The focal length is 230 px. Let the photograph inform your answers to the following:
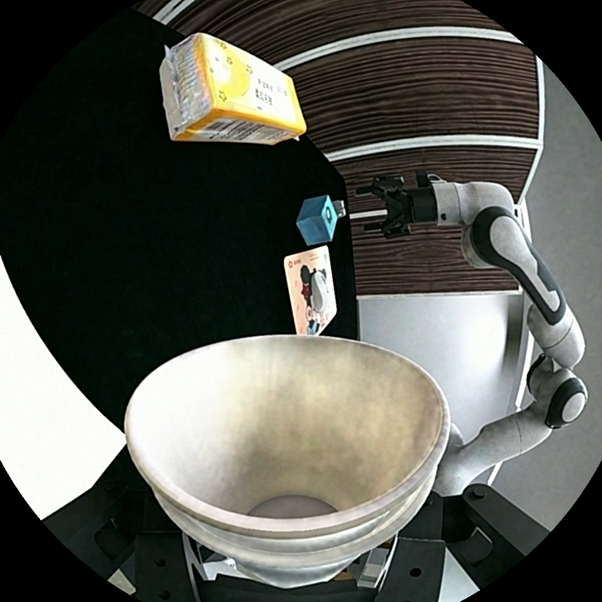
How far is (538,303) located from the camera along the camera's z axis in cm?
24.9

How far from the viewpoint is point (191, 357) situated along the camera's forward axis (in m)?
0.067

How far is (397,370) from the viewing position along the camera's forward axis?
0.210 feet

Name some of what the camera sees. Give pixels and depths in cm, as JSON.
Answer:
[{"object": "small blue box", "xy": [318, 223], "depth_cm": 47.5}, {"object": "white mouse", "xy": [320, 298], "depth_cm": 54.2}, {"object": "yellow tissue pack", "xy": [235, 90], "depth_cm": 18.8}]

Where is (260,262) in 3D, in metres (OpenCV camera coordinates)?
(-0.066, -0.063, 0.376)

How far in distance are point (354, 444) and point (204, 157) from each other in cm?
34.2

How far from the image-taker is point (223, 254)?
30.0 centimetres

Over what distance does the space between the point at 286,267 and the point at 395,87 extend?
2.804 ft

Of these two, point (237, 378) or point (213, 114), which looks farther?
point (213, 114)

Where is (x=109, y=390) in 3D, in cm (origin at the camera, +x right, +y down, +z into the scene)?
(-17.5, 8.1, 15.2)

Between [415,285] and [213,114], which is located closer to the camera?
[213,114]

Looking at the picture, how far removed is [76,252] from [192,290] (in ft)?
0.464

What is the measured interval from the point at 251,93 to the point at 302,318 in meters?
0.425

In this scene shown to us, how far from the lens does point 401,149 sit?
814 mm

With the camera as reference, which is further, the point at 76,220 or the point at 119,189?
the point at 119,189

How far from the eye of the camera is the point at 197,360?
6.9cm

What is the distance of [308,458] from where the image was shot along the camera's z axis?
89mm

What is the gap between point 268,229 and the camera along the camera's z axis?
15.60 inches
